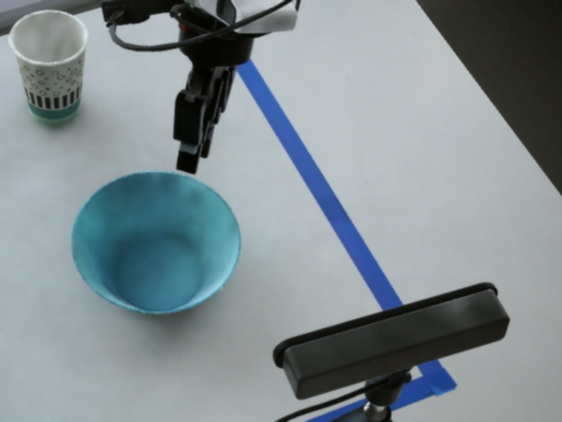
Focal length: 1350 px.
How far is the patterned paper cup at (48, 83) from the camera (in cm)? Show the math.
Real size ≈ 13.1 cm
Edges: (48, 10), (48, 124)
Size in the image = 124 - 10 = 114 px
Distance from the camera = focal length · real size / size in the image = 1350 · 13.1 / 114 = 155.1 cm
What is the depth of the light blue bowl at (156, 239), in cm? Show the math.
Real size ≈ 17.3 cm
Edges: (71, 242), (240, 242)
Size in the image = 240 - 71 = 169 px
Distance from the camera = focal length · real size / size in the image = 1350 · 17.3 / 169 = 138.2 cm
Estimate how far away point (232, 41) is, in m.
1.309
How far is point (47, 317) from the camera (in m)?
1.391
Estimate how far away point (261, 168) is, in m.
1.521
